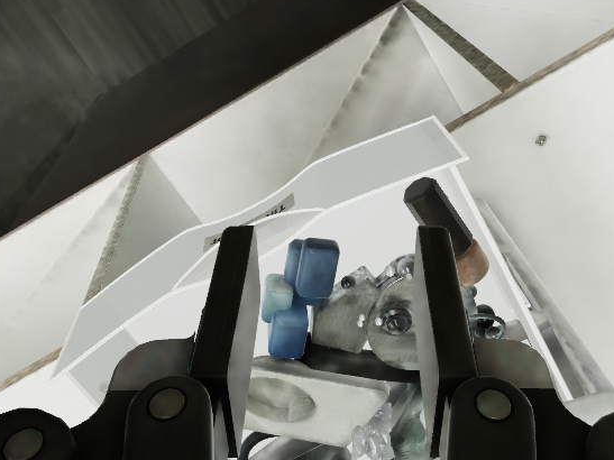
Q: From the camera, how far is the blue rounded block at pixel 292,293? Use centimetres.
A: The blue rounded block at pixel 292,293 sits about 27.4 cm away.
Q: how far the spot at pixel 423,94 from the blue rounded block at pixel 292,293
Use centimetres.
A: Best guess: 46.2 cm.
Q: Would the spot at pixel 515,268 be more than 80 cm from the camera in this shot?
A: No.
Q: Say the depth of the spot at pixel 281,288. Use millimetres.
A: 273 mm.
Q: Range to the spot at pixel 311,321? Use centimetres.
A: Approximately 28.9 cm.
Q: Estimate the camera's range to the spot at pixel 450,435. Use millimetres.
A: It's 100 mm away.
